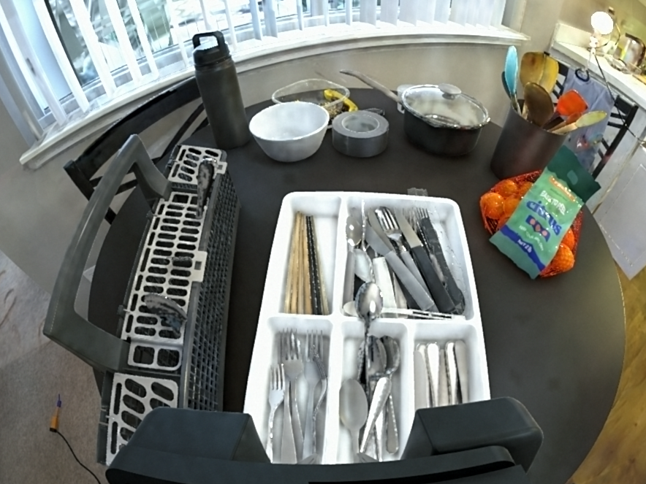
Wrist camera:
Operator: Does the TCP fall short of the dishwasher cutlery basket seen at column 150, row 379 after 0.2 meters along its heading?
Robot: No.
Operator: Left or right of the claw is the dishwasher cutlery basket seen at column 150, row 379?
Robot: Left.
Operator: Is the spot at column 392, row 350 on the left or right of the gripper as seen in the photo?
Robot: Right.
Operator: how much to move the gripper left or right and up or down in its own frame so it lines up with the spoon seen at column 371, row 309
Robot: Right 0.046 meters, then down 0.027 meters.
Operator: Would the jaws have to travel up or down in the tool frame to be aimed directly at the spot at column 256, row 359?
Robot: Down.
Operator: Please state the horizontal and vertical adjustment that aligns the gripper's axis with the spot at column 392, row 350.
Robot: Right 0.076 meters, then down 0.085 meters.
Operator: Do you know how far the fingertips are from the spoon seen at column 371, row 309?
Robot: 0.256 meters.
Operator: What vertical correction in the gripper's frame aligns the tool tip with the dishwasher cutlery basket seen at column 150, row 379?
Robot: Down 0.043 meters.
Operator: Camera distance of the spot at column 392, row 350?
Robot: 0.406 meters.
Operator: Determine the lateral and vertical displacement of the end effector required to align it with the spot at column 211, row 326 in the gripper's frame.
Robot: Left 0.151 meters, then down 0.044 meters.
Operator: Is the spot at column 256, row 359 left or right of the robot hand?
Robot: Left.
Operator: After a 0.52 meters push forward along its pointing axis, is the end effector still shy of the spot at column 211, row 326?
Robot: No.
